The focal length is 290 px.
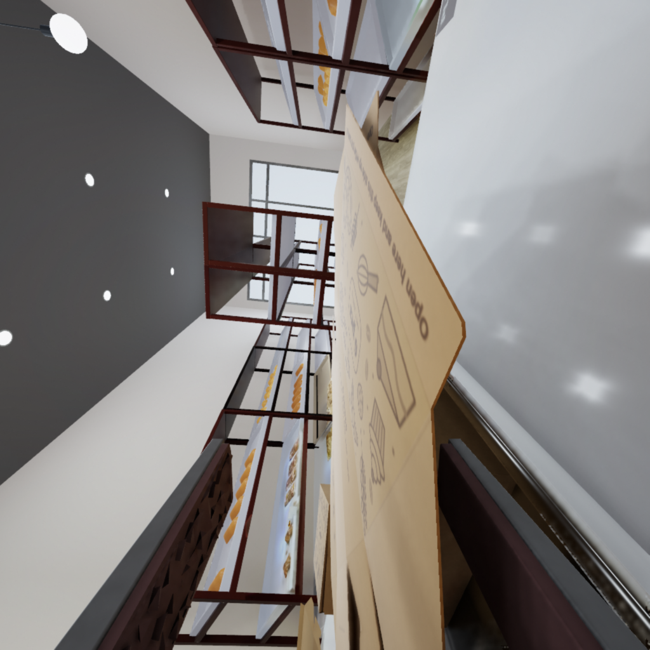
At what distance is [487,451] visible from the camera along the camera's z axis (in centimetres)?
18.1

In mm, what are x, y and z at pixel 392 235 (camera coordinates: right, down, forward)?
(16, -22, 70)

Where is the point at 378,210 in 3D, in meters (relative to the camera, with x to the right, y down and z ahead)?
(0.015, -0.033, 0.083)

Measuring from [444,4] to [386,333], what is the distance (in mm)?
501

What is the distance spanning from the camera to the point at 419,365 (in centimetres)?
5.5

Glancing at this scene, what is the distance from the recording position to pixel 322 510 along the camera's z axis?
0.48 metres

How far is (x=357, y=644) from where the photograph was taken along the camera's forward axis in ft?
0.59

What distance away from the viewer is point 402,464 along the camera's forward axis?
6.8 cm

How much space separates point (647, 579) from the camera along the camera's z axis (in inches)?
3.53

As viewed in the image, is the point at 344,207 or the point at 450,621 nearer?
the point at 344,207

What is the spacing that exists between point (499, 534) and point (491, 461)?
140mm

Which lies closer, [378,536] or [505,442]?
[378,536]

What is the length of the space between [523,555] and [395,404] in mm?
35

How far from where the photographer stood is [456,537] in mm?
75

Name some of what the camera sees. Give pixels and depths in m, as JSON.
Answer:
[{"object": "unfolded cardboard box", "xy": [378, 298], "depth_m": 0.089}]

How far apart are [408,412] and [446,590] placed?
0.762ft

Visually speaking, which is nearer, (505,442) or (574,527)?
(574,527)

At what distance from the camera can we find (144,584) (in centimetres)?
4.7
